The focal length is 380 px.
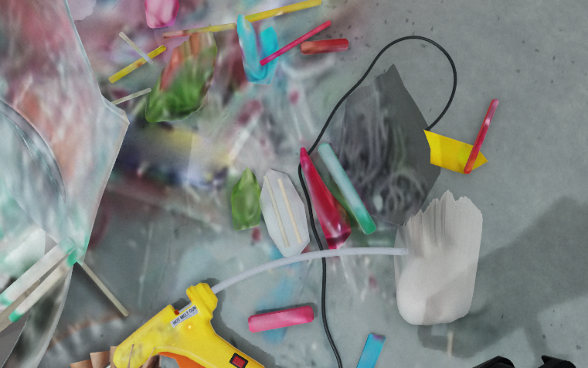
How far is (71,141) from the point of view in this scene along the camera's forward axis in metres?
0.32

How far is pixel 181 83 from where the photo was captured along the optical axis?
426mm

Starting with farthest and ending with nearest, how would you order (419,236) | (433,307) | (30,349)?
(419,236), (433,307), (30,349)

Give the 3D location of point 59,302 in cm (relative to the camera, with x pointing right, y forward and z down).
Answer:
(-16.6, 27.1, 8.4)

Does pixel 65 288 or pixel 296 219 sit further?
pixel 296 219

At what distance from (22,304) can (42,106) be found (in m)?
0.16

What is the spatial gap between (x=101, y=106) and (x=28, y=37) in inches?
3.86

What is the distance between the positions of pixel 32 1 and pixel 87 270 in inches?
10.19

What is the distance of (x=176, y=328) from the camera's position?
347mm

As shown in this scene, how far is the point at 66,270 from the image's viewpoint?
0.27 meters

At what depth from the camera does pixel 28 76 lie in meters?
0.33

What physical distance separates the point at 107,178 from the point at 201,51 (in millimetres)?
214

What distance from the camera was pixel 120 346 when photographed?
340 mm

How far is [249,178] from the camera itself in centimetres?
41.4

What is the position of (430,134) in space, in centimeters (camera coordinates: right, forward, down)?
(16.3, 45.5, -5.8)

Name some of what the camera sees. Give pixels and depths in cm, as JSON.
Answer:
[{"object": "pale teal stick", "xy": [349, 192], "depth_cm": 41.3}, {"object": "red tapered wedge", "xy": [334, 230], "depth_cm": 40.4}, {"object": "yellow hot glue gun", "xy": [189, 334], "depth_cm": 34.7}]

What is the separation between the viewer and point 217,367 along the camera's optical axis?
1.114 feet

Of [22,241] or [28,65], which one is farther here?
[28,65]
